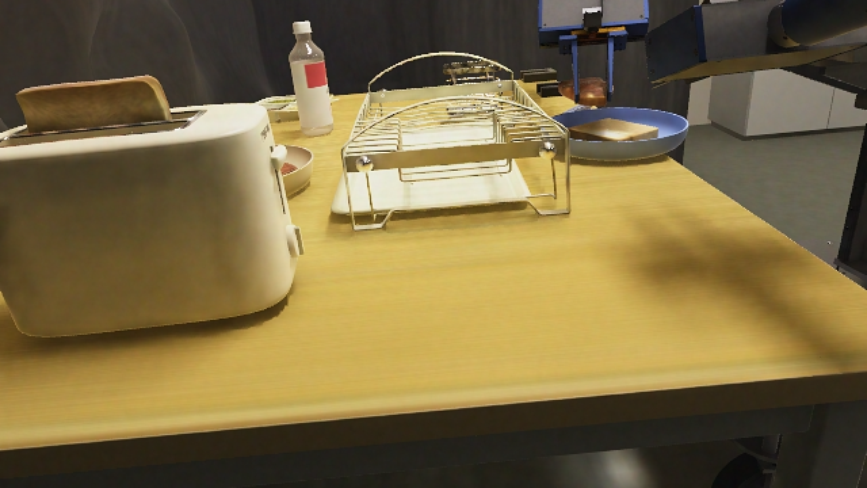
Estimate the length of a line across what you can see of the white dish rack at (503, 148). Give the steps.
Real size ~ 26.4 cm
Edges: (342, 146), (566, 128)
Size in pixels = sqrt((566 - 342)**2 + (146 - 128)**2) = 225 px
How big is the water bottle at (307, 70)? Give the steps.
Real size ~ 17.7 cm
Edges: (302, 33), (317, 135)
Size in pixels = sqrt((317 - 302)**2 + (135 - 33)**2) = 103 px
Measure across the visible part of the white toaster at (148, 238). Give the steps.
Real size ~ 16.7 cm
Edges: (135, 123), (158, 325)
Size in pixels = sqrt((158 - 135)**2 + (325 - 123)**2) = 203 px
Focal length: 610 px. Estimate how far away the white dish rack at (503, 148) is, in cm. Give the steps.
Depth = focal length * real size / size in pixels = 610 * 26.4 / 225 = 71.6 cm
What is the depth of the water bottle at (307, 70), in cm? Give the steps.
Depth = focal length * real size / size in pixels = 610 * 17.7 / 103 = 104.8 cm
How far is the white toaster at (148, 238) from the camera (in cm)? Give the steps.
Depth = focal length * real size / size in pixels = 610 * 16.7 / 203 = 50.2 cm
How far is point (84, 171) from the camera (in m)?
0.453
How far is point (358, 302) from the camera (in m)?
0.542
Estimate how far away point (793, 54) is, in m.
0.496
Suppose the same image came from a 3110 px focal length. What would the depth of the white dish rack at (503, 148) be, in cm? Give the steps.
Depth = focal length * real size / size in pixels = 3110 * 26.4 / 225 = 364.9 cm
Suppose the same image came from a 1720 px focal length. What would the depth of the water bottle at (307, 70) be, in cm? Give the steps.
Depth = focal length * real size / size in pixels = 1720 * 17.7 / 103 = 295.6 cm
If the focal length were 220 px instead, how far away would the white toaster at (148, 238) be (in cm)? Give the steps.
Depth = focal length * real size / size in pixels = 220 * 16.7 / 203 = 18.1 cm
